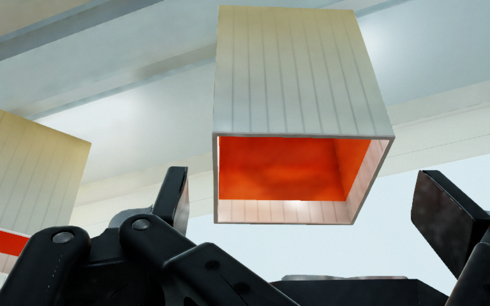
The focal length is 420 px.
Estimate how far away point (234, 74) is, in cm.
18.3
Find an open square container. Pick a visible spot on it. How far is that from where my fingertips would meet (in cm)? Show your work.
Where the fingertips would meet: pixel (296, 174), depth ≈ 16.9 cm
Open square container: pixel (278, 159), depth ≈ 24.0 cm
Forward = object depth - fingertip depth = 24.0 - 16.9 = 7.1 cm
Right of the fingertips ≈ -0.2 cm
Down from the fingertips ≈ -0.5 cm
Straight-line distance = sqrt(forward^2 + right^2 + down^2) = sqrt(7.1^2 + (-0.2)^2 + (-0.5)^2) = 7.1 cm
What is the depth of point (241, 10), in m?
0.22
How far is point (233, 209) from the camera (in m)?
0.22
